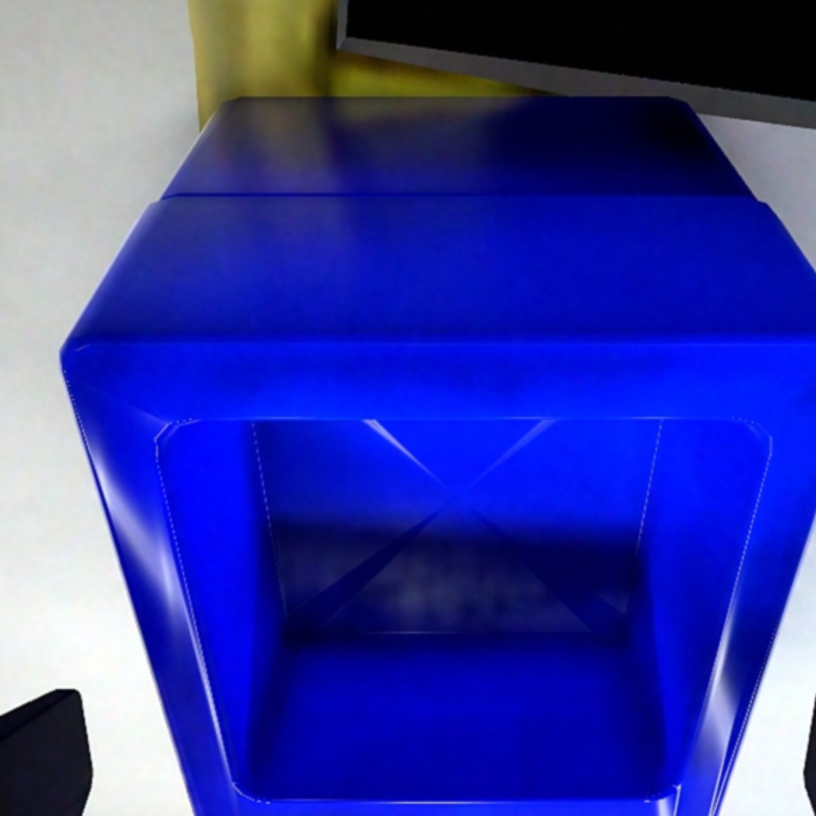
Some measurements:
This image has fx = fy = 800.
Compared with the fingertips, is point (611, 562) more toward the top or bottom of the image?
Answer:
top
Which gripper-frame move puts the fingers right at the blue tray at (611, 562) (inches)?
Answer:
1.0 right / 0.2 up / 1.2 forward
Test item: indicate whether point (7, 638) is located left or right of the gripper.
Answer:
left
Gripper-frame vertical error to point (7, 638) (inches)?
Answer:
2.0 down
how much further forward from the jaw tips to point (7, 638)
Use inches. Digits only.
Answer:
3.6
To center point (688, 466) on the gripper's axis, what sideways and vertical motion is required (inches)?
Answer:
1.2 right / 1.2 up
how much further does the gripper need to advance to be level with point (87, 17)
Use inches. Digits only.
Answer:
2.1
